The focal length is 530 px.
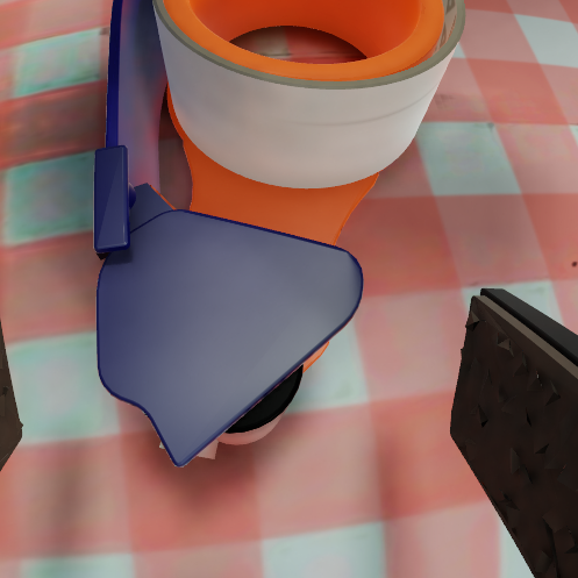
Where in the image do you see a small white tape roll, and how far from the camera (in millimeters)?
(211,102), 125 millimeters

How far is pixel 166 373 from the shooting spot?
0.080 metres

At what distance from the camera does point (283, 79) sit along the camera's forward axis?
0.109 metres

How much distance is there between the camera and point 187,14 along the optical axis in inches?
4.60

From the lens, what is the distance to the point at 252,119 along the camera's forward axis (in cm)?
12.3

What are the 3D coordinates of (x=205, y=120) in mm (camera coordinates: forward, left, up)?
(135, 21, 45)

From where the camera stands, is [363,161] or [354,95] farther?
[363,161]

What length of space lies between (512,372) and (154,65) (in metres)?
0.127

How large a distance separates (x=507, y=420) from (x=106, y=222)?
67 millimetres

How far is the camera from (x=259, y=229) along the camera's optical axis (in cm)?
8.9

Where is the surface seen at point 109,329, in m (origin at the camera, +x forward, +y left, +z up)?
(0.082, 0.028, -0.006)

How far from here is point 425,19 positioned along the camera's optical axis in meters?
0.122

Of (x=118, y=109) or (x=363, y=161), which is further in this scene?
(x=363, y=161)

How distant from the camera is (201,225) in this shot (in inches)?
3.49

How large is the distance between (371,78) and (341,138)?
19mm

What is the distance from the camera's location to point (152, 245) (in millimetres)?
87

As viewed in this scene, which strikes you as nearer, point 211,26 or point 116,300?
point 116,300

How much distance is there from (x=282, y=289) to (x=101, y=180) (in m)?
0.035
